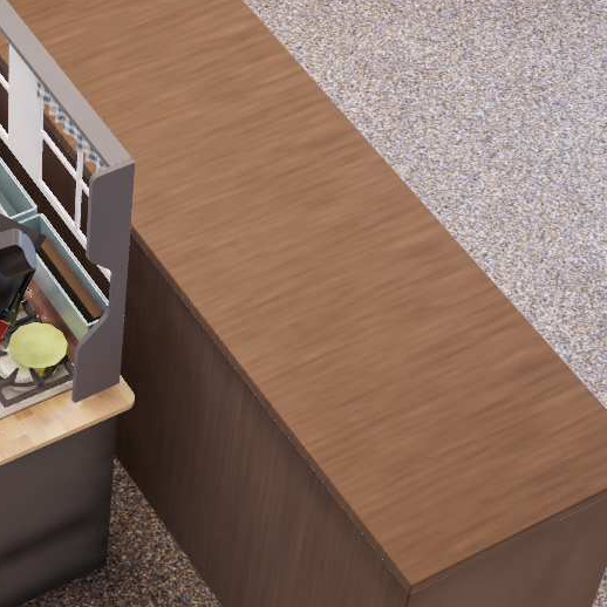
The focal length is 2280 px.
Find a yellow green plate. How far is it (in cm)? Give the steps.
Pixel: (29, 350)
Endpoints: (9, 342), (66, 349)
Apparent size = √((66 − 9)² + (349 − 342)²) = 57 px
True size ≈ 9.5 cm
Depth = focal length × true size / apparent size = 2280 × 9.5 / 57 = 380.0 cm
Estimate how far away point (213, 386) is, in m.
3.767
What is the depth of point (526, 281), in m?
4.664
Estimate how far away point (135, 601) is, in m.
4.101
